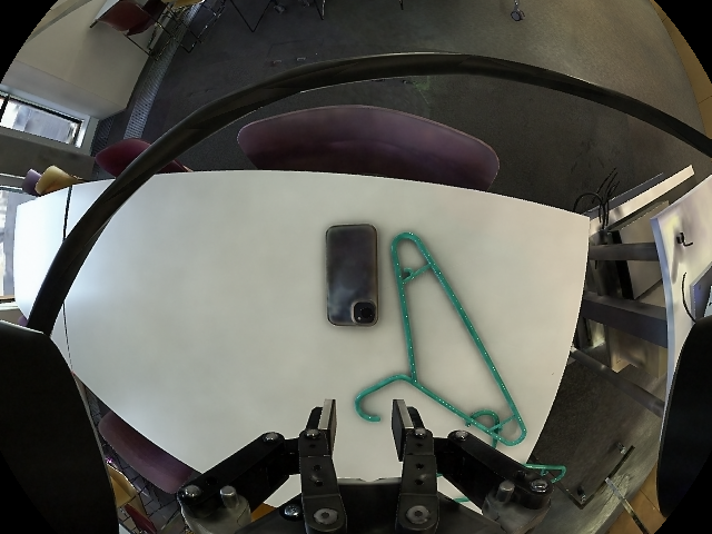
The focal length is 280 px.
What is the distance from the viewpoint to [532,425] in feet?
1.200

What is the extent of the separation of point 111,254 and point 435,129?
819 millimetres

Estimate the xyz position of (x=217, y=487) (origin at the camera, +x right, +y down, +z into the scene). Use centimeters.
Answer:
(-4.8, 7.6, 6.5)

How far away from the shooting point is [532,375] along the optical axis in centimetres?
36.8

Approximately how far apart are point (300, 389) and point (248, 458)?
383mm

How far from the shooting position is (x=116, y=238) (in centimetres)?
53.3

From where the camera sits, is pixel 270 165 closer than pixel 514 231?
No

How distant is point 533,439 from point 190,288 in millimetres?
720

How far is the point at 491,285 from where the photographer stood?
381 millimetres

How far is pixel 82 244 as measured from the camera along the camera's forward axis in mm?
27

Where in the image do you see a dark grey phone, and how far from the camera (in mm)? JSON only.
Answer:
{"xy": [357, 289], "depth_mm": 407}

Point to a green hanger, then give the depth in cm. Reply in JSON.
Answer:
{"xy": [442, 278], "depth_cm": 38.4}

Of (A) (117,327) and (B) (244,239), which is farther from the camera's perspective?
(A) (117,327)

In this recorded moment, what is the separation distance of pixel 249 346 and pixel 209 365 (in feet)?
0.389

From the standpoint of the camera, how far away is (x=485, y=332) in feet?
1.258

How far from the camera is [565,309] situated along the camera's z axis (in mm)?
356

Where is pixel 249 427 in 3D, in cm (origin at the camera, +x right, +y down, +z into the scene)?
(-21.5, 32.5, 46.5)

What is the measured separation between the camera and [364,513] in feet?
0.204

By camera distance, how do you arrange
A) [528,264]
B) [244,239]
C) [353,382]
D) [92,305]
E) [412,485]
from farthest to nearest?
[92,305] > [244,239] > [353,382] > [528,264] > [412,485]
